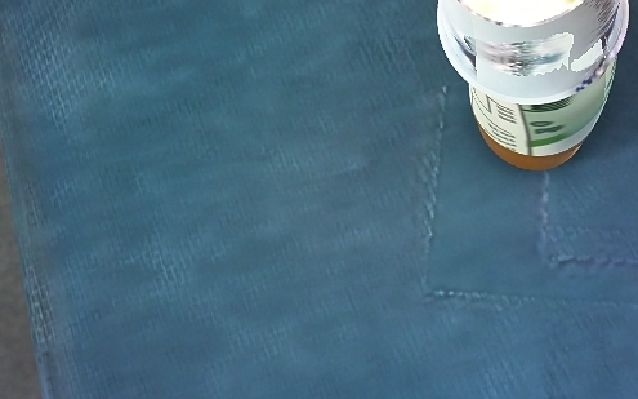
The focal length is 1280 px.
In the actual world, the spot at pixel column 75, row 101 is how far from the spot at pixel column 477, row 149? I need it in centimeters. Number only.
19.9
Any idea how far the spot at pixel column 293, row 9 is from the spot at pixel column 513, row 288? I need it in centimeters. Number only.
17.4
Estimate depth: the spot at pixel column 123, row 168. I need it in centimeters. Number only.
61.9
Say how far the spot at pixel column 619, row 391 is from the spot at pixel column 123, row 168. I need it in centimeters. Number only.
25.4
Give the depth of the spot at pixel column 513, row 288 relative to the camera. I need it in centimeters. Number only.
57.5
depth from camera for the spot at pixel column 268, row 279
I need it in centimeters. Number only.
59.4
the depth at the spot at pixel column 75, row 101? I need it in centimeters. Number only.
63.1
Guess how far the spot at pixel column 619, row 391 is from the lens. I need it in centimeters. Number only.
55.7
